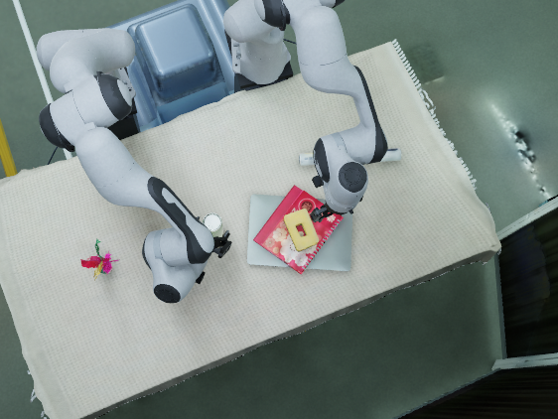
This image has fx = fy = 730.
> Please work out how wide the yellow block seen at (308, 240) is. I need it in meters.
0.07 meters
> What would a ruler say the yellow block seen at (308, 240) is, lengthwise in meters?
0.11 meters
